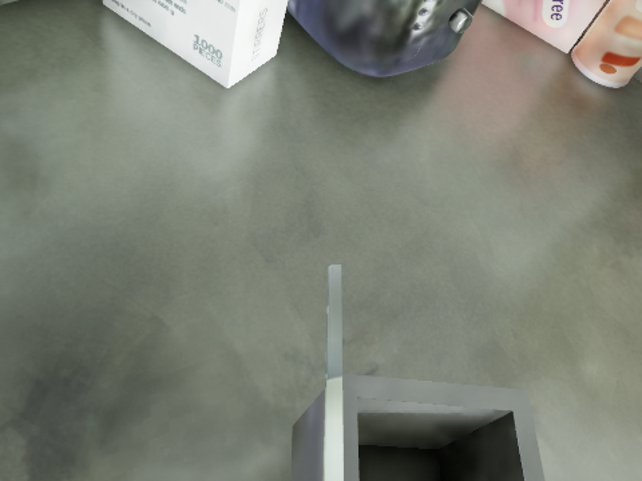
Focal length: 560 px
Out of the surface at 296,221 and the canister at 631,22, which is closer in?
surface at 296,221
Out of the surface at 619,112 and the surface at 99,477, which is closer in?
surface at 99,477
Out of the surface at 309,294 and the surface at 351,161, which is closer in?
surface at 309,294
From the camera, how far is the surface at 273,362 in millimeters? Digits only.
352
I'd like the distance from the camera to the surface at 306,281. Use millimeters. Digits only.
392
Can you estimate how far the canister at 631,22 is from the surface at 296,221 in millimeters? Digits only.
429
